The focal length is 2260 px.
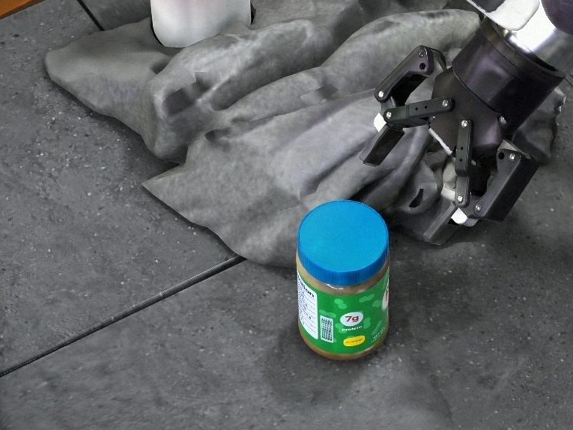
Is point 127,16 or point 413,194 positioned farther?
point 127,16

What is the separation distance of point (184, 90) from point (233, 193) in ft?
0.329

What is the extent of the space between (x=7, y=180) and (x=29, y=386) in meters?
0.221

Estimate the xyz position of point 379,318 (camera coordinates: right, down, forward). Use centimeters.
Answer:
(7.6, 8.4, 183.9)

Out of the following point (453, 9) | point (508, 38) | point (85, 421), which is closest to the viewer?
point (508, 38)

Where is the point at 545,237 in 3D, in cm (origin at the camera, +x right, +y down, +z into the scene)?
(22.3, 2.0, 194.0)

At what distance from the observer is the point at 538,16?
1.677 m

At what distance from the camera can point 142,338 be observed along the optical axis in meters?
1.886

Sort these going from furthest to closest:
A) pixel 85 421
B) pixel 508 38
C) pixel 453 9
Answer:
pixel 453 9
pixel 85 421
pixel 508 38

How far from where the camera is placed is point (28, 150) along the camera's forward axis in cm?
201.6

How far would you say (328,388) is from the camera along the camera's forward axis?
1852 millimetres

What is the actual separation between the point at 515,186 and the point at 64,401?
417 mm

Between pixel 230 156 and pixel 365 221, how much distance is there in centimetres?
17.2

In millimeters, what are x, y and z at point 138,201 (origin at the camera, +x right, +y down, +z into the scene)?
(-130, -11, 1978)

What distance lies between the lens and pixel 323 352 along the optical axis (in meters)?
1.858

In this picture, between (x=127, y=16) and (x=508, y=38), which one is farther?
(x=127, y=16)

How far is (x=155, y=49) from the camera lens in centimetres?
206.0

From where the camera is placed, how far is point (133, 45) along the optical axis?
2052mm

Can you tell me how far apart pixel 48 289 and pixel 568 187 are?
0.459 metres

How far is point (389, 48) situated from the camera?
6.388 ft

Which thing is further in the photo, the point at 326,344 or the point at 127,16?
the point at 127,16

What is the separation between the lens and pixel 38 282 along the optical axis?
1928 millimetres

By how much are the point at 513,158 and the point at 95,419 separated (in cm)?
41.0
